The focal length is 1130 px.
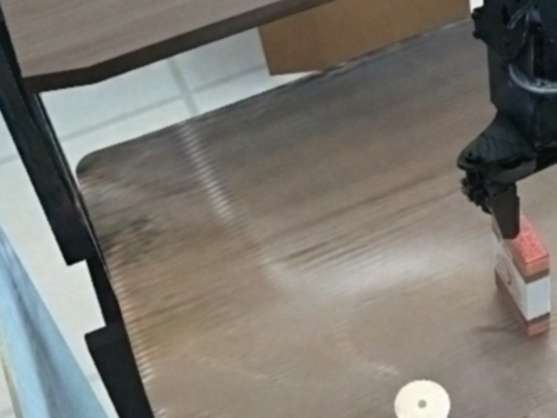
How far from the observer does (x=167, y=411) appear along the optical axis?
706 millimetres

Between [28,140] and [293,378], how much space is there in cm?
27.7

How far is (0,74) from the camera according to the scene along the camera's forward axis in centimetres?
82.0

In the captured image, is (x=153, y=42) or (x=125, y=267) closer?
(x=153, y=42)

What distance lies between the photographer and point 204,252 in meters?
0.79

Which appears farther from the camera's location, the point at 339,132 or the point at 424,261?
the point at 339,132

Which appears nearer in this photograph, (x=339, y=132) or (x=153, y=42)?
(x=153, y=42)

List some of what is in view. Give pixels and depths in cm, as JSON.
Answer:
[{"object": "white spool", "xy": [422, 400], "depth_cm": 62.0}]

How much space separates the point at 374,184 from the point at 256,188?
0.09m

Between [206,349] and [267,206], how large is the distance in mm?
122

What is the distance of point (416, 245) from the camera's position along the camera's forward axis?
0.76m

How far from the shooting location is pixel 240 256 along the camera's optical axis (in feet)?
2.55

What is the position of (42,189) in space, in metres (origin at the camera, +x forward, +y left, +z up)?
(0.844, 0.172, 0.015)

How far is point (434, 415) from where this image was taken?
0.61 m

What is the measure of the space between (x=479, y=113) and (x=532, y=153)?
25.1 centimetres

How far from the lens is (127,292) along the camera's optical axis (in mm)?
775

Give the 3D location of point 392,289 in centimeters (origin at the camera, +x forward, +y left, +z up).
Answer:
(73.5, -7.4, -5.3)

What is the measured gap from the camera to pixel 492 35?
539 millimetres
